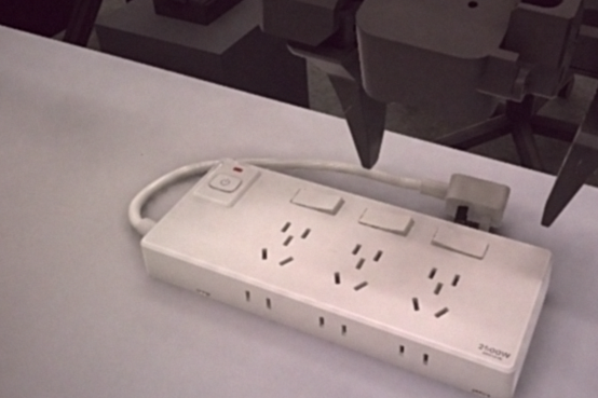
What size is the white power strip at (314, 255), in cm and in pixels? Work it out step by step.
True size ≈ 21.1 cm
Edge pixels: (171, 208), (534, 329)
Size in pixels = sqrt((534 - 171)^2 + (329 - 208)^2) = 383 px
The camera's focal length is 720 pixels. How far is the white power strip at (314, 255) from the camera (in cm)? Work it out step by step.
Depth = focal length * true size / size in pixels = 720 * 21.1 / 383 = 39.7 cm
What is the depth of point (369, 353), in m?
0.36
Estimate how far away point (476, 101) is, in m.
0.23
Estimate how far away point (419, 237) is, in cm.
39.5
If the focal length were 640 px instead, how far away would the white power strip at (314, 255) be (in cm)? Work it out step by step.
Depth = focal length * true size / size in pixels = 640 * 21.1 / 383 = 35.3 cm
